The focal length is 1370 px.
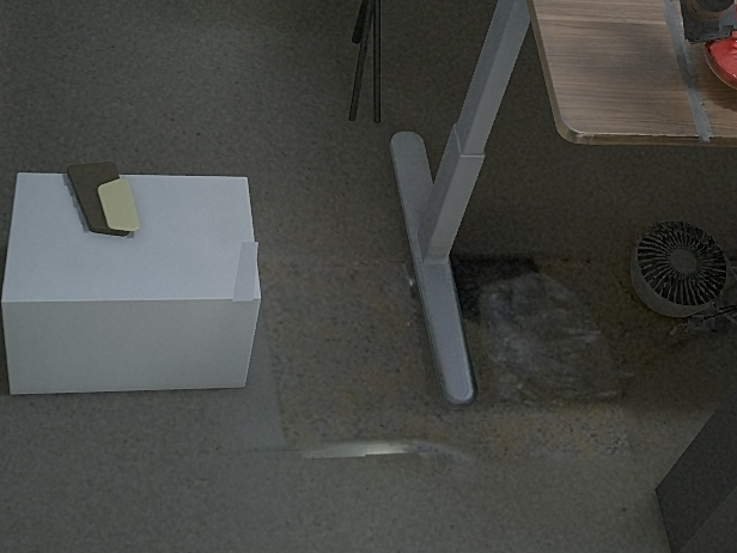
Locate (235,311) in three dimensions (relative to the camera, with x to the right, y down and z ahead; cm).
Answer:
(-22.7, 6.0, 235.4)

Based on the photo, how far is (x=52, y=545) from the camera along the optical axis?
7.737 feet

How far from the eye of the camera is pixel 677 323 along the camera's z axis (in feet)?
9.223

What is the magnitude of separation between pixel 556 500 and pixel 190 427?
692mm

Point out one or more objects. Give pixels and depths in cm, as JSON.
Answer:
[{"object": "floor fan", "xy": [657, 267], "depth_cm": 279.2}, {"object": "white box", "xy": [101, 320], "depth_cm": 232.6}]

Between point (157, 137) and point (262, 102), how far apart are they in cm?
24.8

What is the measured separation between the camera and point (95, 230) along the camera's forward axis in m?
2.337

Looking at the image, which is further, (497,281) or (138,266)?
(497,281)

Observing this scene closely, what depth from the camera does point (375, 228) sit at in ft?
9.313

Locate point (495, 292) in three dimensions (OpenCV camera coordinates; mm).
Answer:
(261, 33, 2797)

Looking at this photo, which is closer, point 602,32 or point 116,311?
point 602,32

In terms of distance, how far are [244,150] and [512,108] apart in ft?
2.066

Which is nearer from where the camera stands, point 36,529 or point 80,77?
point 36,529

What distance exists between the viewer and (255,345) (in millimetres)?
2637

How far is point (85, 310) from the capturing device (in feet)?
7.532

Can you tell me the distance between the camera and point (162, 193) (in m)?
2.414

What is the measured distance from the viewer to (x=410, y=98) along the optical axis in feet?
10.022

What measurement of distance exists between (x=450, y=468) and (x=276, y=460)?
32.3 centimetres
